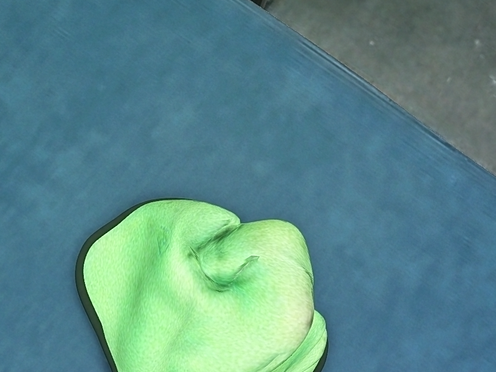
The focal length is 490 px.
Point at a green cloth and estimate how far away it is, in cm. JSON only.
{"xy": [177, 312], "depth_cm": 32.9}
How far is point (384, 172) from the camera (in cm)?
44.3
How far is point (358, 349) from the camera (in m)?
0.40
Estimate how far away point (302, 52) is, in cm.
46.0
